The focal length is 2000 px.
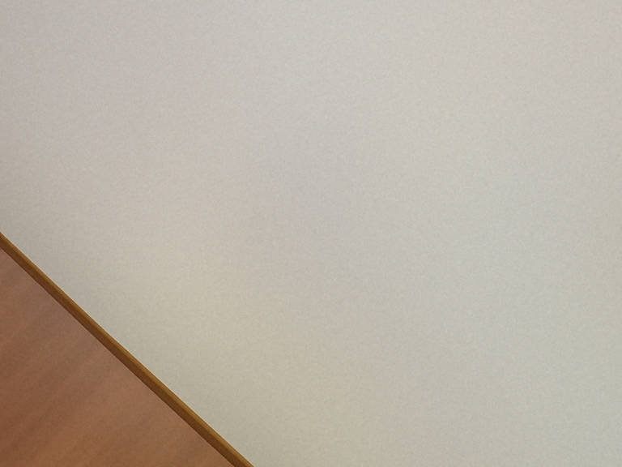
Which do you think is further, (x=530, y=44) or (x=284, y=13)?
(x=284, y=13)

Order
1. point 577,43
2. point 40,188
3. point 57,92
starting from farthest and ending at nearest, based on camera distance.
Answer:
point 40,188, point 57,92, point 577,43

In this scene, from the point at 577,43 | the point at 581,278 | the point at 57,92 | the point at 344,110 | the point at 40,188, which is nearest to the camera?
the point at 577,43

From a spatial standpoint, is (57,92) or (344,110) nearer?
(344,110)

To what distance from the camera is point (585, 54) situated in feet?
1.132

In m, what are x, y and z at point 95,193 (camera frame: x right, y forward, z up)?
(-0.059, 0.544, 0.011)

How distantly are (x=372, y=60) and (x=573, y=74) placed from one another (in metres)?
0.059

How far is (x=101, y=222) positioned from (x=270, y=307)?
71 millimetres

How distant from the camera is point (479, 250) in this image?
41.3cm

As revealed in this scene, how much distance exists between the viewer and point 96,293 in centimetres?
59.0

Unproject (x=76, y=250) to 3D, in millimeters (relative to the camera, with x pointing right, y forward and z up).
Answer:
(-68, 582, -5)

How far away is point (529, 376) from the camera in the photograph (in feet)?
1.405

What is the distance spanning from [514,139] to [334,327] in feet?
0.391

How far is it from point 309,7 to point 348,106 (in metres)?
0.024

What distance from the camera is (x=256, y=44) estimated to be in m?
0.430

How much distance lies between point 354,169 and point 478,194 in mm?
41

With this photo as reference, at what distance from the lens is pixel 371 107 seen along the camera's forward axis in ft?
1.347

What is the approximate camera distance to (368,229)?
17.43 inches

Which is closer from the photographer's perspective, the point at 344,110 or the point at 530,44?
the point at 530,44

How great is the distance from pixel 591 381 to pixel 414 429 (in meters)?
0.084

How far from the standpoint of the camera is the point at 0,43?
532 millimetres

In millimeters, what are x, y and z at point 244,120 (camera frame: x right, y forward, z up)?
(-15, 456, 26)

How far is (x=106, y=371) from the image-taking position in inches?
23.83
